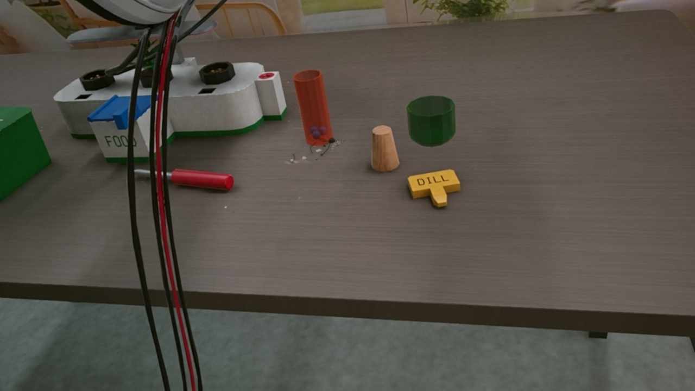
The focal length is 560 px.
distance from camera to the dome seen at (429, 123)? Answer: 67.0 cm or so.
Checking: how far is the wooden plug seen at (380, 161) from my camera right now? Answer: Around 65.8 cm.
How far is the dome seen at (429, 123) to the wooden plug seen at (380, 161)? Answer: Roughly 7.6 cm in a straight line.
What's the as-the-crow-flies distance from the vial seen at (312, 99) to the octagonal black holder seen at (86, 84)? Answer: Best guess: 37.5 cm.
Quick one: depth of the dill marker seen at (425, 182)? Answer: 61.6 cm from the camera.
Estimate how far from the lens the octagonal black holder seen at (86, 84) is. Answer: Maybe 83.8 cm.
How far back from the lens is the vial seen at (312, 99)? Answer: The vial seen at (312, 99) sits about 70.1 cm away.
